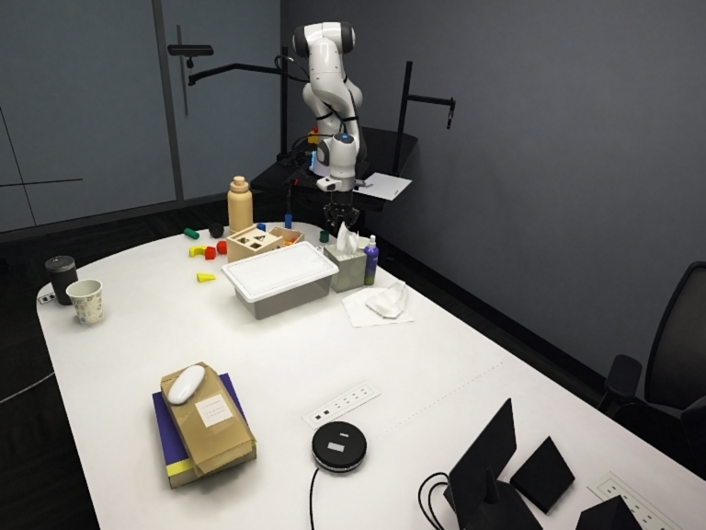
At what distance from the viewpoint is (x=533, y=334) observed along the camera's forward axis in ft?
8.427

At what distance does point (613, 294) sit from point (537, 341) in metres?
0.531

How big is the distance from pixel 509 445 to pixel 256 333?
0.764m

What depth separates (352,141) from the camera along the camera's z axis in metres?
1.533

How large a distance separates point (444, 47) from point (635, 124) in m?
1.110

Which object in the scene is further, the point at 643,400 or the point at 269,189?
the point at 643,400

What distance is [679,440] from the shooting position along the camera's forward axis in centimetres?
150.1

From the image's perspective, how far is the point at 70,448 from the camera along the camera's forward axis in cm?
183.2

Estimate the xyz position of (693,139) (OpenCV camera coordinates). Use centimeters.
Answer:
(130.5, -48.1, 176.1)

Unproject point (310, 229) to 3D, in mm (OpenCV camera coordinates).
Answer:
(-186, -154, 2004)

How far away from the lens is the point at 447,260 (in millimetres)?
2949

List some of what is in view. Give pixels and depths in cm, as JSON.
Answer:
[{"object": "black conference puck", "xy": [334, 449], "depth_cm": 102.7}, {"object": "crumpled paper towel", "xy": [390, 306], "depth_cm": 152.8}, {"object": "tissue box", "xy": [352, 279], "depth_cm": 160.7}]

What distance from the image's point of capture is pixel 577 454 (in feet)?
3.635

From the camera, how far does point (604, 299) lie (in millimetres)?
2202

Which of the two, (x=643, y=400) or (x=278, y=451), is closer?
(x=278, y=451)

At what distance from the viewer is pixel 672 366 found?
1.549 m

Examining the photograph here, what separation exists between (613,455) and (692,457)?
1.864ft

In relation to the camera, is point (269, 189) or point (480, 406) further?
point (269, 189)
